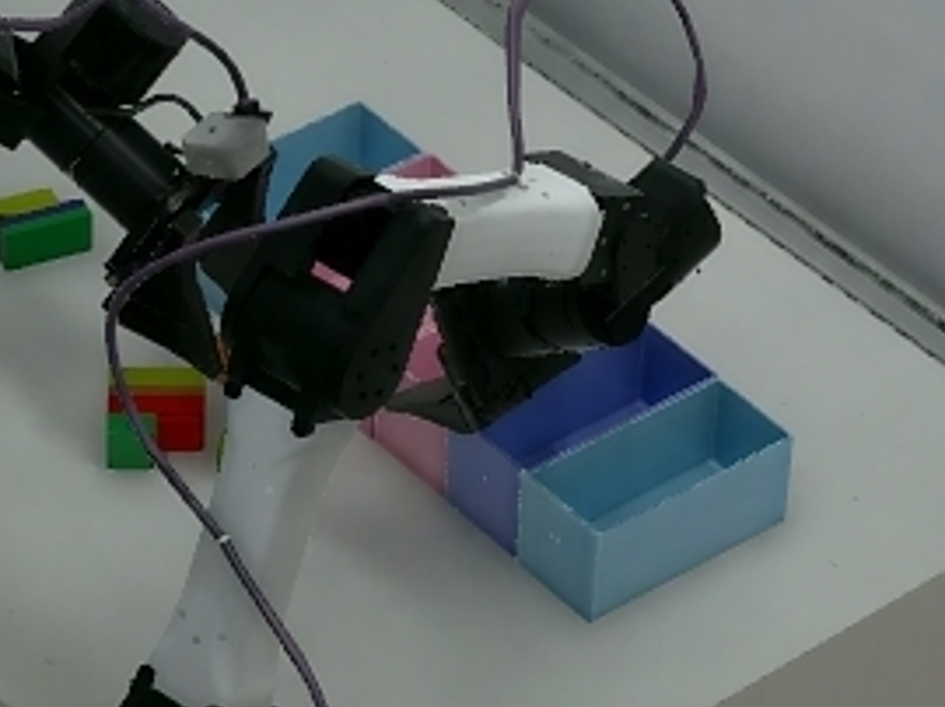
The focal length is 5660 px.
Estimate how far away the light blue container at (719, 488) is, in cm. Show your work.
Physical size: about 19.5 cm
Edge pixels: (518, 566), (788, 430)
Size in pixels = sqrt((788 - 518)^2 + (566 - 430)^2) = 302 px
Distance = focal length * physical size / size in pixels = 5660 * 19.5 / 302 = 365.5 cm
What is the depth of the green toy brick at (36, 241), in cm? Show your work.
Physical size: about 6.8 cm
Edge pixels: (0, 251), (94, 227)
Size in pixels = sqrt((94 - 0)^2 + (251 - 227)^2) = 97 px
Distance = focal length * physical size / size in pixels = 5660 * 6.8 / 97 = 396.8 cm
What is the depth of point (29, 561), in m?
3.613
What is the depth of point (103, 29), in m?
3.570
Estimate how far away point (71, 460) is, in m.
3.694
